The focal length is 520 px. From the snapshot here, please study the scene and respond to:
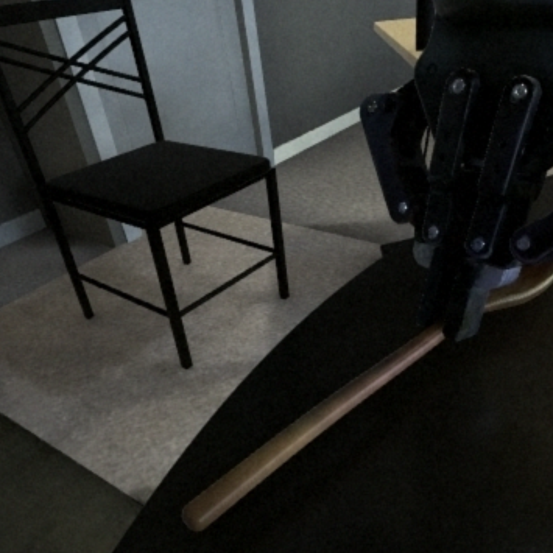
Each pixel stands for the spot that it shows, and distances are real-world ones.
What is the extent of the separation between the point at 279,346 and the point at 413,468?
0.097 metres

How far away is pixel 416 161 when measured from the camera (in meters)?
0.247

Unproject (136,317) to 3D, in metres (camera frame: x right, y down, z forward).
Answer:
(-0.444, 0.134, 1.715)

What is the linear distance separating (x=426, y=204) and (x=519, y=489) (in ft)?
0.405

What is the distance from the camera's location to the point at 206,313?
1679mm

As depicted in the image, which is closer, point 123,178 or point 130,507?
point 130,507

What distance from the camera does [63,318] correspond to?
1763 mm

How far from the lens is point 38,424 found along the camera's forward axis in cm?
133.8

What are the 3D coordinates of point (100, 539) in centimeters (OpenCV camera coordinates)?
(-34.8, 52.3, 103.3)

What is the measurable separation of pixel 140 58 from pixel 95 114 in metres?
0.433

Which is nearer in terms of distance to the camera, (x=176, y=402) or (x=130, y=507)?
(x=130, y=507)

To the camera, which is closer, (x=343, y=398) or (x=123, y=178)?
(x=343, y=398)

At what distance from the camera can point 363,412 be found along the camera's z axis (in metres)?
0.216

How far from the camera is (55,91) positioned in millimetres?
1925

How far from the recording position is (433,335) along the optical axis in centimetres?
22.4

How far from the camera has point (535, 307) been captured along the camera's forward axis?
0.263 m

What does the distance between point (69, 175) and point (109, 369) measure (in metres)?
0.551
